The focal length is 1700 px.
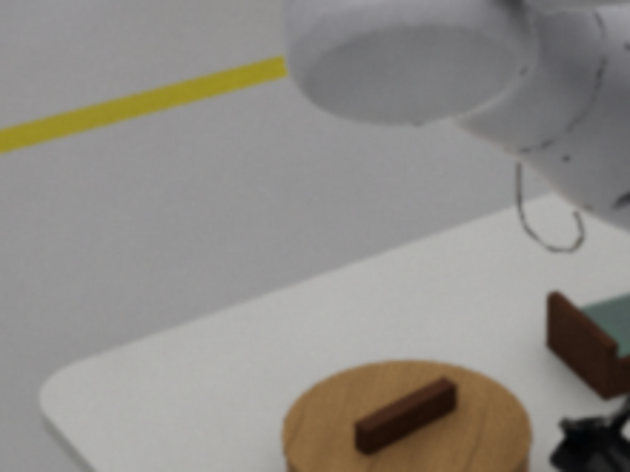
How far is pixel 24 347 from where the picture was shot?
2.622 m

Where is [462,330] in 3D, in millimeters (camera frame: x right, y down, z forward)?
(121, 77, 1386)

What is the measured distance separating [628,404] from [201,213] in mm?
2071

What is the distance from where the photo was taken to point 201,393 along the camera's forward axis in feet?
4.340

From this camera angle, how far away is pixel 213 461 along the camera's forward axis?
124.5 cm

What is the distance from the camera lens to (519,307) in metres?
1.413

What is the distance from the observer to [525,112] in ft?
2.491

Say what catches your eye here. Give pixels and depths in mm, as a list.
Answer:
- tub lid (428,439): 1179 mm

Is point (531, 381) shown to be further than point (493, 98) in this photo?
Yes

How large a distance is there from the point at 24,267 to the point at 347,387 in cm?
167.0

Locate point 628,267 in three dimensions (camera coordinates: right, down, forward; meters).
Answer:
(0.272, 0.027, 1.463)

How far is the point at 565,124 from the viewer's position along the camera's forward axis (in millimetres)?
777

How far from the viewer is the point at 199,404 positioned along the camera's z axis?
1.309 metres

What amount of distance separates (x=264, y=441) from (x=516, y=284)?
30.0cm

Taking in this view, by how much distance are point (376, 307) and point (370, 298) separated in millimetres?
15

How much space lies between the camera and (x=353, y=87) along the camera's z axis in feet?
2.259
